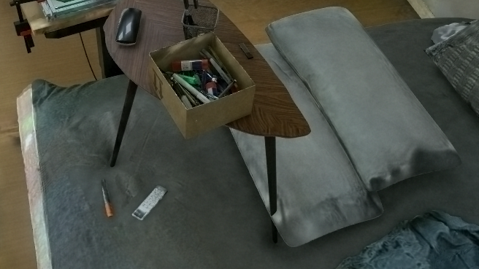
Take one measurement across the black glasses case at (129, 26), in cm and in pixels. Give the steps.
Real size ≈ 6.5 cm
Endpoints: (118, 24), (139, 28)
Apparent size = √((139 - 118)² + (28 - 24)²) = 21 px
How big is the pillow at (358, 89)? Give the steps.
Real size ≈ 71.7 cm
Endpoints: (308, 11), (415, 176)
Apparent size = √((415 - 308)² + (176 - 11)²) = 197 px
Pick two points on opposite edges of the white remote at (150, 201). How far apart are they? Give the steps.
Real size ≈ 13.9 cm
Endpoints: (136, 217), (163, 187)
Apparent size = √((163 - 136)² + (217 - 187)²) = 40 px
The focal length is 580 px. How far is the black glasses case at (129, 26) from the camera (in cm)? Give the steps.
Depth = focal length · real size / apparent size = 580 · 6.5 / 21 = 179.5 cm
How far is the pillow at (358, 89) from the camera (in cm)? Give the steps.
Depth = focal length · real size / apparent size = 580 · 71.7 / 197 = 211.1 cm
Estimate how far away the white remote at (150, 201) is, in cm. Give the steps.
Depth = focal length · real size / apparent size = 580 · 13.9 / 40 = 201.6 cm
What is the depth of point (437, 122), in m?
2.13
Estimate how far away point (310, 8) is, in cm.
338.1
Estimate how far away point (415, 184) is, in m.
1.98
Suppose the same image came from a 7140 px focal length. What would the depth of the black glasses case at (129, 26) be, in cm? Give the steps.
Depth = focal length · real size / apparent size = 7140 · 6.5 / 21 = 2210.0 cm
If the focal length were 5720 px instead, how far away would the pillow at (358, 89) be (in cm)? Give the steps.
Depth = focal length · real size / apparent size = 5720 · 71.7 / 197 = 2081.8 cm
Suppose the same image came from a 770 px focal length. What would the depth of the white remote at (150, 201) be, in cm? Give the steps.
Depth = focal length · real size / apparent size = 770 · 13.9 / 40 = 267.6 cm
